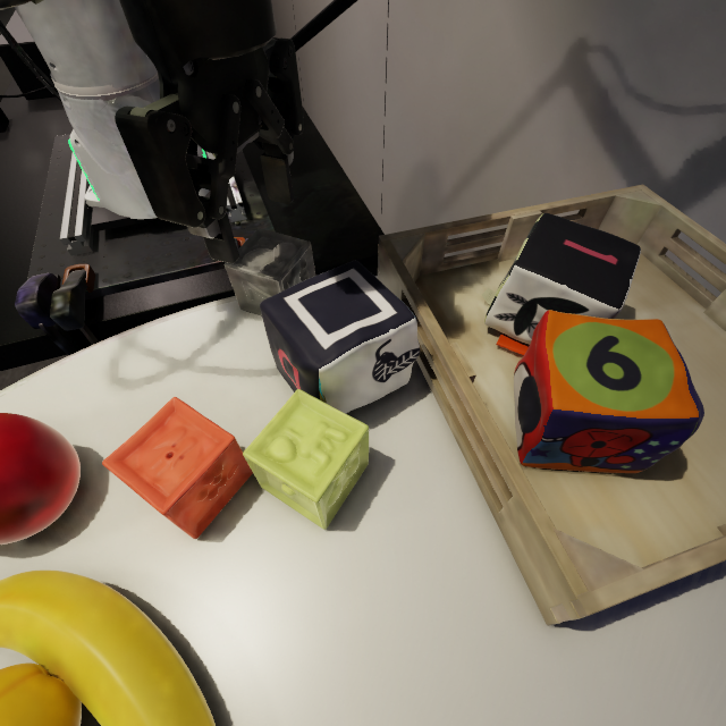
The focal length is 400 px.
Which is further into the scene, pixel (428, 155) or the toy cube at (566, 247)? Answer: pixel (428, 155)
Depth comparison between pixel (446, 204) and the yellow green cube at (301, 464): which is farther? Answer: pixel (446, 204)
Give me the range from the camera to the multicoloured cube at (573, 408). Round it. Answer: 0.21 meters
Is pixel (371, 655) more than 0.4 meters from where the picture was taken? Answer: no
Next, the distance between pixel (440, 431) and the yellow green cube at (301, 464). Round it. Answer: 0.11 meters
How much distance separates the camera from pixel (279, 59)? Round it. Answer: 0.26 meters
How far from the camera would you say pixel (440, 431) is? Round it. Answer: 0.29 meters
